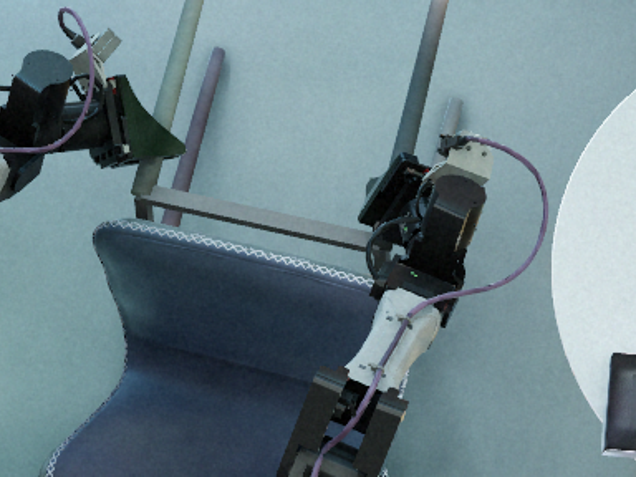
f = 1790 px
**Question:** Is the spot at pixel <48, 146> further back in the scene than the spot at pixel <534, 439>?
(A) Yes (B) No
**Answer:** (B)

**Question:** Distance, the spot at pixel <534, 439> to the spot at pixel <48, 146>?
(A) 1 ft (B) 3 ft
**Answer:** (B)

**Question:** Which is nearer to us in this shot, the spot at pixel <529, 298> or the spot at pixel <575, 244>?
(A) the spot at pixel <529, 298> (B) the spot at pixel <575, 244>
**Answer:** (B)

**Question:** From this vantage point, how far off is the spot at pixel <143, 312>?
(A) 66 ft (B) 8 ft (C) 32 ft (D) 16 ft
**Answer:** (B)

**Question:** Estimate, in the real 3D scene, the distance from the spot at pixel <486, 224> to the spot at pixel <269, 143>.
(A) 2 ft (B) 1 ft
**Answer:** (B)

**Question:** depth of the spot at pixel <269, 143>
(A) 8 ft (B) 13 ft (C) 20 ft
**Answer:** (A)

